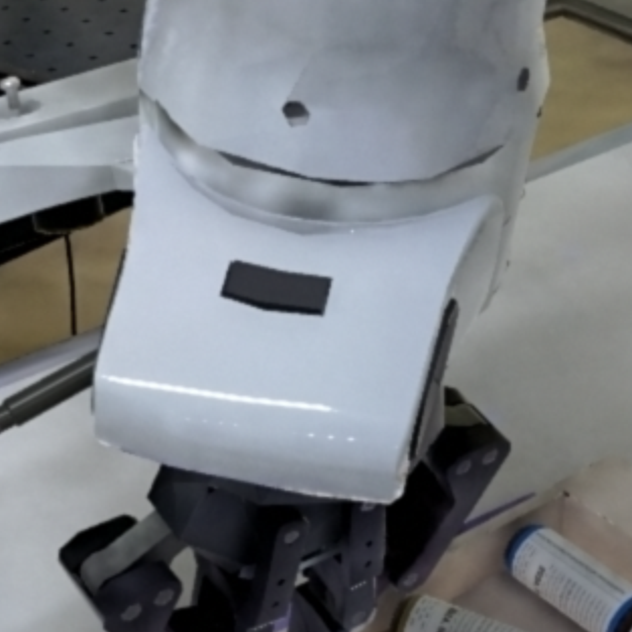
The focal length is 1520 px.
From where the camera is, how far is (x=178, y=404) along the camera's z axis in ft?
0.94

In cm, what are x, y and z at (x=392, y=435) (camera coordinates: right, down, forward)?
(1.4, 2.2, 28.4)

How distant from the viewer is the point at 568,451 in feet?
2.29

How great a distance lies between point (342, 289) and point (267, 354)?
2.1 centimetres

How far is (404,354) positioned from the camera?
11.50 inches

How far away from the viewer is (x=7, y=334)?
6.963 feet

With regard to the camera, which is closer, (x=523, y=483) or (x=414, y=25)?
(x=414, y=25)

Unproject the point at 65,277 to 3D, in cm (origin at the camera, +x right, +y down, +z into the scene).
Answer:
(-37.1, -5.7, 225.1)

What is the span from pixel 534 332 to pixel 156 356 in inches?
20.20

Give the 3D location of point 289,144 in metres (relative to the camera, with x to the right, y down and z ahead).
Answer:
(-0.005, -0.033, 0.296)

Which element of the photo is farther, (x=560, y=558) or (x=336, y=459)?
(x=560, y=558)

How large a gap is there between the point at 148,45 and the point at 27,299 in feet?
6.30

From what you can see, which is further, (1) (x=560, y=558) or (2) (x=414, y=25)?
(1) (x=560, y=558)

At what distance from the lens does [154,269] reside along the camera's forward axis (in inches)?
11.88

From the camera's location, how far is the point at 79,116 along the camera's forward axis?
38.6 cm

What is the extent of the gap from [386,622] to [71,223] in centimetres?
25.5

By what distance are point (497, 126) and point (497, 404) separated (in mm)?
434

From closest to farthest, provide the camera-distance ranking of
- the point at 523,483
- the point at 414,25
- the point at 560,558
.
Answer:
the point at 414,25 < the point at 560,558 < the point at 523,483

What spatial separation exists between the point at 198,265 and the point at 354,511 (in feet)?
0.42

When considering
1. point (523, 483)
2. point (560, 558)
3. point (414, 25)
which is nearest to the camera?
point (414, 25)

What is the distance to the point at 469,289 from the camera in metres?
0.32

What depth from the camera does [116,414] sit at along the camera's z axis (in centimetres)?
29.0

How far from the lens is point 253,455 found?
0.29 metres
